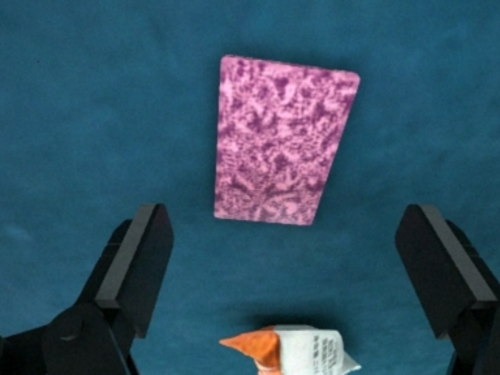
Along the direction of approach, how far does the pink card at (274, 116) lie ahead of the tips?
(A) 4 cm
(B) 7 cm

(A)

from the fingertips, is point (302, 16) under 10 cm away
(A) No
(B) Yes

(B)

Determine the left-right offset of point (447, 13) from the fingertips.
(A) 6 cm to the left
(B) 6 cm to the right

(B)

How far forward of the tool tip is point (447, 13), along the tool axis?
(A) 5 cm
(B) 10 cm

(A)

